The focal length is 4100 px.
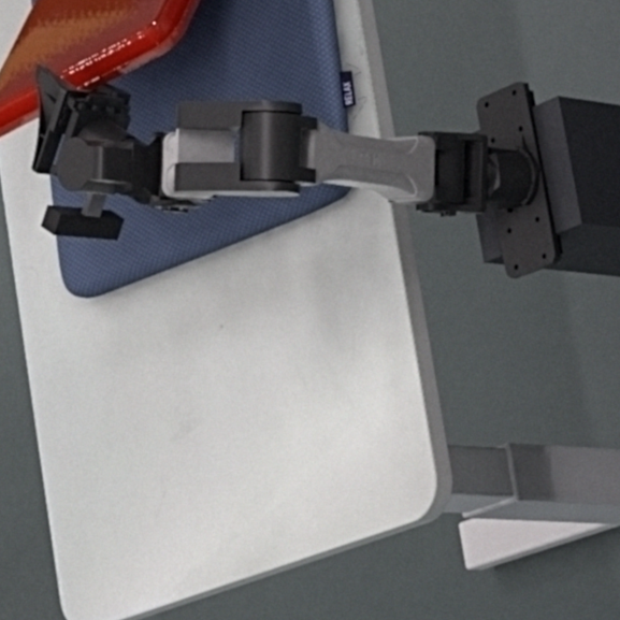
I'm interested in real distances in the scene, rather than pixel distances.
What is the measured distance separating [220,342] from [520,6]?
2.985 feet

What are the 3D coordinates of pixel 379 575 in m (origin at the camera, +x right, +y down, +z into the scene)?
(0.091, 0.346, 5.366)

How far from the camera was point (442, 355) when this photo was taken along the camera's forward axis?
5312 millimetres

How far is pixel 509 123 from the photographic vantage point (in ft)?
14.180

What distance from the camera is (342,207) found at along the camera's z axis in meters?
4.419

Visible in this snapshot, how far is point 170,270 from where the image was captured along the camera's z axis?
181.19 inches

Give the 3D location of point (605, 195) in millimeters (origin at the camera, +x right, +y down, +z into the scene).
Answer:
(308, -120, 4297)

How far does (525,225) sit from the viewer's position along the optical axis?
4.297m

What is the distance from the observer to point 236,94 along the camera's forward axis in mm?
4494

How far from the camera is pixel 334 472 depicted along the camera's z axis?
4.402 m

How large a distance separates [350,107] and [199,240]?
0.792ft

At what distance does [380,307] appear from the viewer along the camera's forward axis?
4.369 m

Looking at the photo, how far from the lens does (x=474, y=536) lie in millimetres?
5197

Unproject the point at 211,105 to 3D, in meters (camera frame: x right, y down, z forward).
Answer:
(-0.097, -0.201, 4.038)

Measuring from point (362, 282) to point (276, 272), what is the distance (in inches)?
5.18
